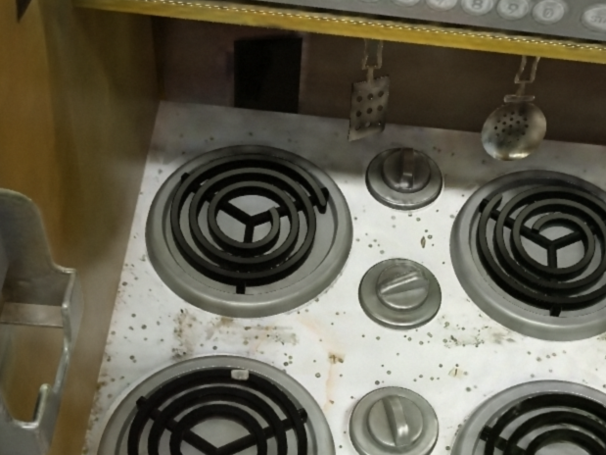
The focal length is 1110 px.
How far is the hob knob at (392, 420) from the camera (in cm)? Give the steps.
Actual size ≈ 3.4 cm
Opposite edges: (369, 409), (420, 435)
Size in the image = √((420 − 369)² + (435 − 409)²) = 57 px
Depth = focal length × actual size / size in the image = 1110 × 3.4 / 57 = 66.2 cm
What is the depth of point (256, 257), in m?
0.71
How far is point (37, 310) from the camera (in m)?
0.45
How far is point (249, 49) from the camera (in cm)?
75.1
